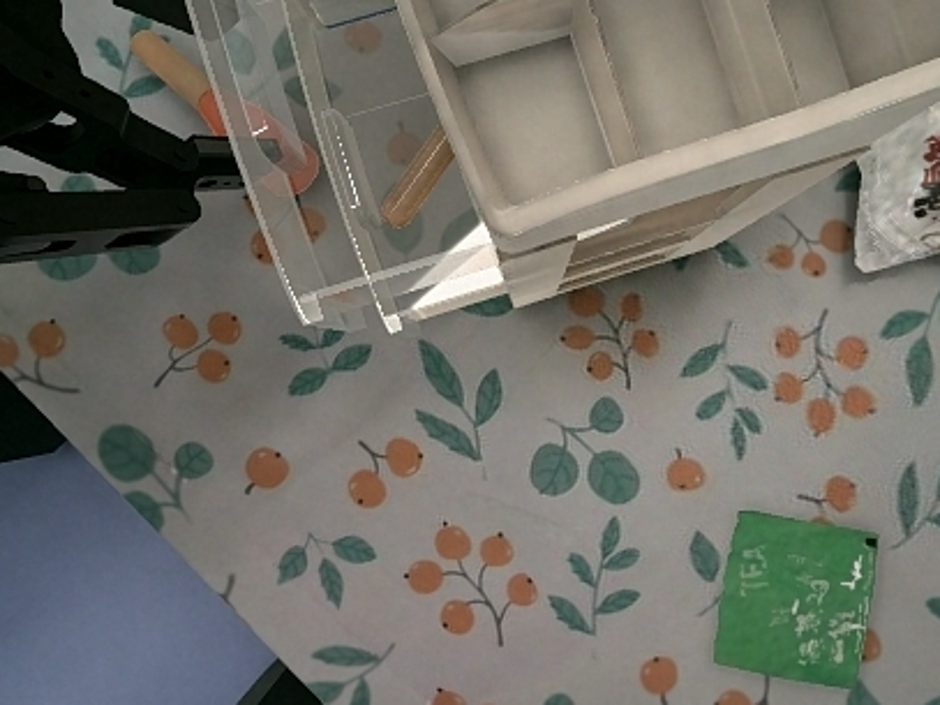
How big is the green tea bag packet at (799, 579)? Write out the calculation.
Actual size ≈ 9.6 cm
Opposite edges: (782, 677), (809, 522)
Size in pixels = √((809 - 782)² + (677 - 522)²) = 157 px
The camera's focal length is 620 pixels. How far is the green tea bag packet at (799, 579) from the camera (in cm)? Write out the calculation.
Depth = focal length × actual size / size in pixels = 620 × 9.6 / 157 = 37.9 cm
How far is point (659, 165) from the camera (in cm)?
16.5
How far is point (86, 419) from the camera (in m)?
0.374
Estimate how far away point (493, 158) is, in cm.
20.0
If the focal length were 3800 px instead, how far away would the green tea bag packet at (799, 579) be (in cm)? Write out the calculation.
Depth = focal length × actual size / size in pixels = 3800 × 9.6 / 157 = 232.4 cm
